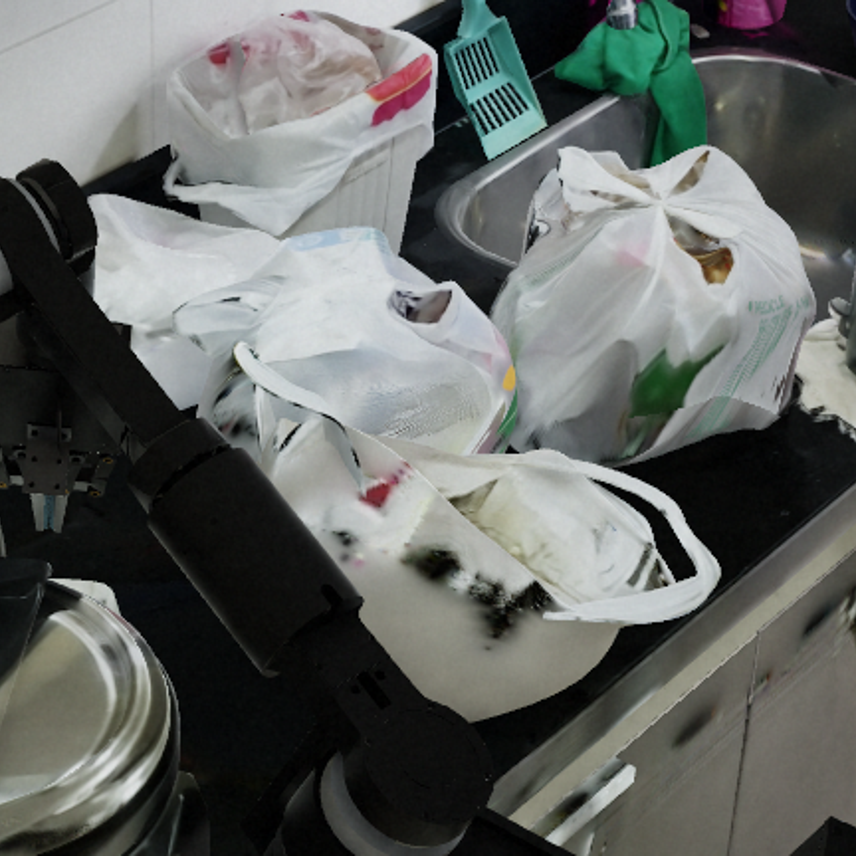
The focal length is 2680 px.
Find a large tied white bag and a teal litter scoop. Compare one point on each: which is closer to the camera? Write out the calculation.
Large tied white bag: at (720, 323), depth ≈ 186.1 cm
Teal litter scoop: at (472, 32), depth ≈ 240.6 cm
Comparison: 186.1 < 240.6
Closer: large tied white bag
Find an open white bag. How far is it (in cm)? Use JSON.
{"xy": [543, 561], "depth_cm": 170.1}
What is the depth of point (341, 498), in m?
1.652
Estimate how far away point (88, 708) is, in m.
1.421
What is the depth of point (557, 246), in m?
1.981
